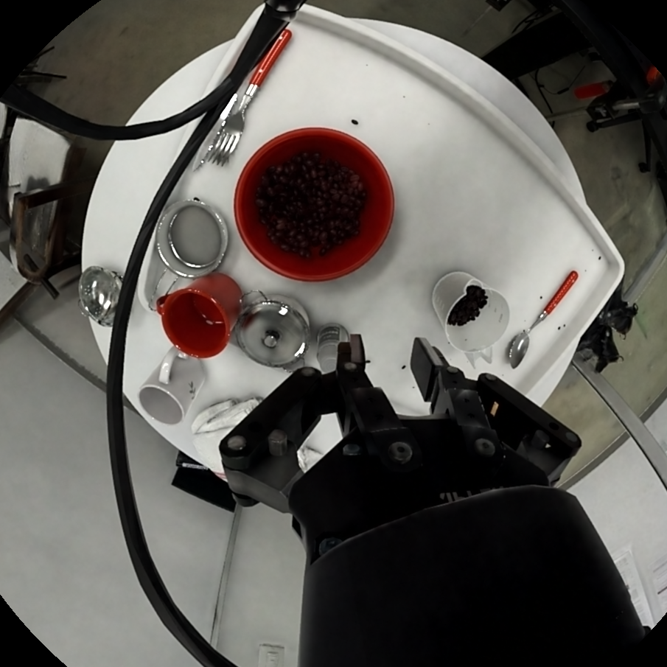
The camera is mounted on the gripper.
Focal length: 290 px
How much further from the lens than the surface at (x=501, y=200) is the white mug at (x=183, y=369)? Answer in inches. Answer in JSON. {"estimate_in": 3.6}
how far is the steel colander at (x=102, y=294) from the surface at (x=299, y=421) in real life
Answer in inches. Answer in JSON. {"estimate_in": 18.0}
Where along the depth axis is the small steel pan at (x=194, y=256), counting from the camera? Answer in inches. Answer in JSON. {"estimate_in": 13.7}
